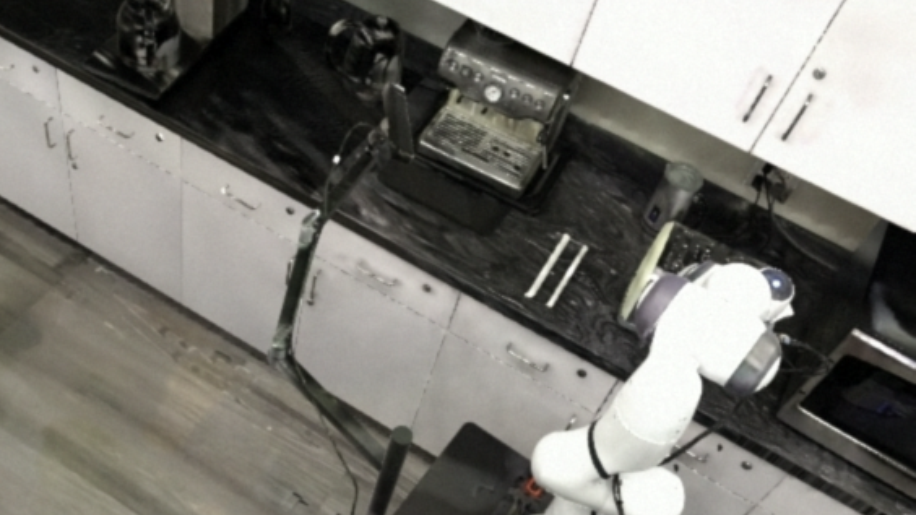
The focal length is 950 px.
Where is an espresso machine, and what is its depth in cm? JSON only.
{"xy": [491, 83], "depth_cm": 219.7}
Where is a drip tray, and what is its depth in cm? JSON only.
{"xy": [491, 177], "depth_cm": 235.6}
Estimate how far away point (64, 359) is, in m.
2.881
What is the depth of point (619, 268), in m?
2.322
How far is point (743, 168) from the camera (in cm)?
235.6
